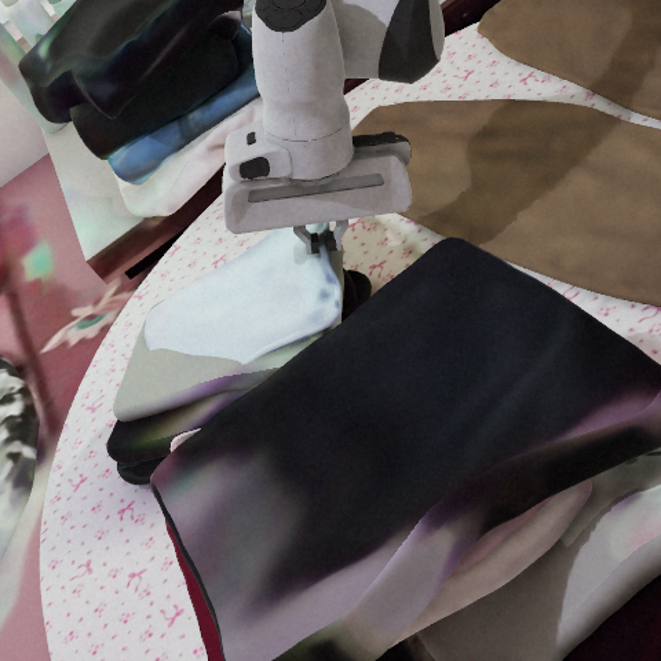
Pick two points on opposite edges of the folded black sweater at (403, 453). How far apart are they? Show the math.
Physical size ≈ 35.1 cm
Edges: (205, 600), (590, 315)
Size in the image = sqrt((590 - 205)^2 + (600 - 315)^2) = 479 px
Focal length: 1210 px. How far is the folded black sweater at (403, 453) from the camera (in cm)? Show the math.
Distance from the camera = focal length * physical size / size in the image = 1210 * 35.1 / 479 = 88.7 cm
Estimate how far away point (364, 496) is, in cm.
84.8
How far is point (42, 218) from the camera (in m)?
2.127
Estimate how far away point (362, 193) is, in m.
1.275
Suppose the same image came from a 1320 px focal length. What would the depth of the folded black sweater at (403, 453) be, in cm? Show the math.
Distance from the camera = focal length * physical size / size in the image = 1320 * 35.1 / 479 = 96.7 cm
